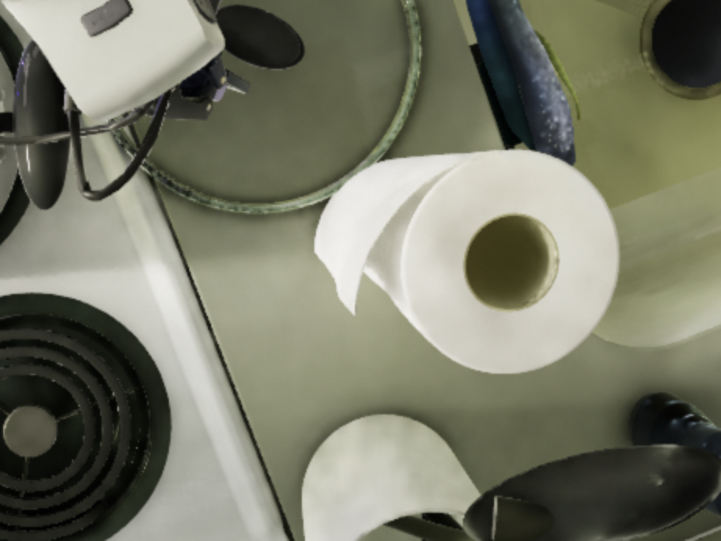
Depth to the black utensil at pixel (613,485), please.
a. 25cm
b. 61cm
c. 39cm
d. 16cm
c.
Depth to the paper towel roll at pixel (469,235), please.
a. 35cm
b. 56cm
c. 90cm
a.
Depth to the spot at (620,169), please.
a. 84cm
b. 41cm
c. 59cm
a.
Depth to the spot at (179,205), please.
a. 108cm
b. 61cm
b.
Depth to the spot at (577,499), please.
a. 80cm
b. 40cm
b.
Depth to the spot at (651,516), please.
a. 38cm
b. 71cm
a.
